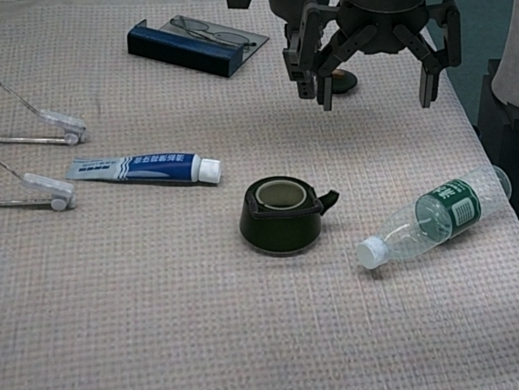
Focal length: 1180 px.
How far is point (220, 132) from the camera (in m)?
1.601
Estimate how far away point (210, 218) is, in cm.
143.9
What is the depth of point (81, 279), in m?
1.329
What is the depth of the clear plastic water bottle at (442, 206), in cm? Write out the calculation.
Physical size ~ 6.1 cm
Edges: (433, 189), (457, 234)
Size in pixels = sqrt((457 - 433)**2 + (234 - 189)**2) = 51 px
Distance = focal length * physical size / size in pixels = 1180 * 6.1 / 51 = 141.1 cm
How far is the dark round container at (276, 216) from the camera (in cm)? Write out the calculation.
Physical size ~ 9.8 cm
Edges: (243, 202), (321, 227)
Size in pixels = sqrt((321 - 243)**2 + (227 - 202)**2) = 82 px
Distance = focal length * physical size / size in pixels = 1180 * 9.8 / 82 = 141.0 cm
